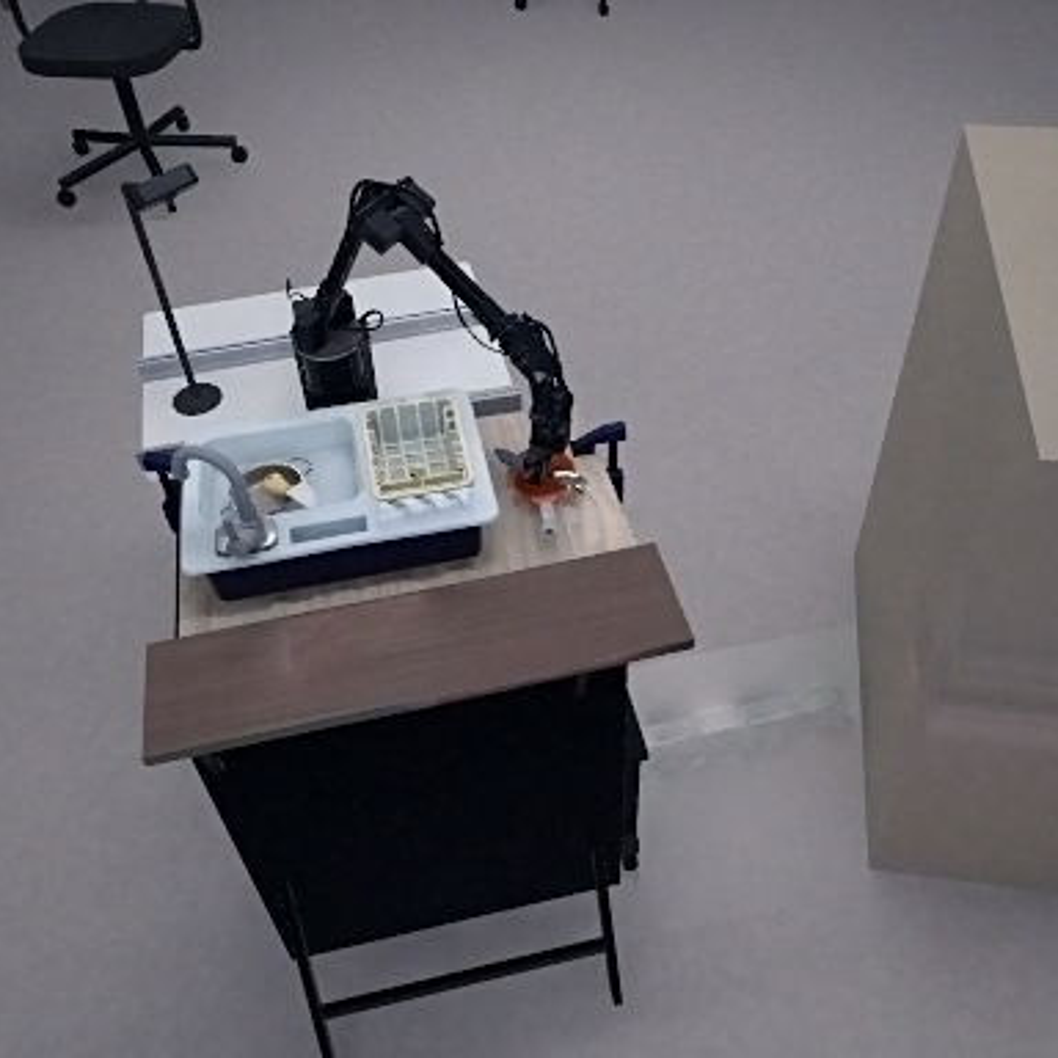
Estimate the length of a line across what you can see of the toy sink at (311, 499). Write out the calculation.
True size ≈ 38.9 cm
Endpoints: (182, 521), (487, 470)
Size in pixels = √((487 − 182)² + (521 − 470)²) = 309 px
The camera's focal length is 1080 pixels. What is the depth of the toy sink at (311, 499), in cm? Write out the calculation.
Depth = focal length × true size / size in pixels = 1080 × 38.9 / 309 = 136.0 cm
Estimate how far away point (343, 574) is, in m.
1.363
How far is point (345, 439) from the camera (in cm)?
150.3
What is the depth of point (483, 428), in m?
1.589
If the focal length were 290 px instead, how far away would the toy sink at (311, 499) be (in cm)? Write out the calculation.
Depth = focal length × true size / size in pixels = 290 × 38.9 / 309 = 36.5 cm
